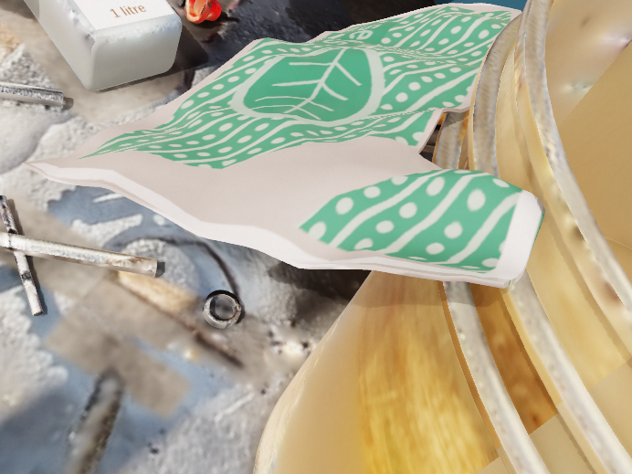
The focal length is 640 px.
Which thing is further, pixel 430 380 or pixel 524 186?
pixel 430 380

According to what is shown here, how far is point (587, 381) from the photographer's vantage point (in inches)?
5.23

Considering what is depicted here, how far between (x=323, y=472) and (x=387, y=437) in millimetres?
63

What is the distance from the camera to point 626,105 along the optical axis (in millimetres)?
297

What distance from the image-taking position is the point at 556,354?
136mm

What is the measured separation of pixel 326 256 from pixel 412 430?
0.09 meters

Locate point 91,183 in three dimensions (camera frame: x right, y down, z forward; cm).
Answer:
(-5.8, -1.4, 16.1)

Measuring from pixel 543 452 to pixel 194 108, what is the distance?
13.9 centimetres

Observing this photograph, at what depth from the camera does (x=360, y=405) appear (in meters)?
0.24

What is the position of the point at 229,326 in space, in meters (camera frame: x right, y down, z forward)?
(-0.055, 0.056, 0.405)

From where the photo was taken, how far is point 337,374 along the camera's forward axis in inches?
10.86

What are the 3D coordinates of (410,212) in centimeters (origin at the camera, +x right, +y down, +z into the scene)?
(2.0, -0.6, 14.2)

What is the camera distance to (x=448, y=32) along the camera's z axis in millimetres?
259

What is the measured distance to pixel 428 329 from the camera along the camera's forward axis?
19.2cm

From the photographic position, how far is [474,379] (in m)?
0.15

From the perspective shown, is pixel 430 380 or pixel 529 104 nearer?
pixel 529 104

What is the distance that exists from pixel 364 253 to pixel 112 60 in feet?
1.24

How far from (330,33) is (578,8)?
0.10 m

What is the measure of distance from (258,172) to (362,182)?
0.03 metres

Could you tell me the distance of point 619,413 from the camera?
0.419 feet
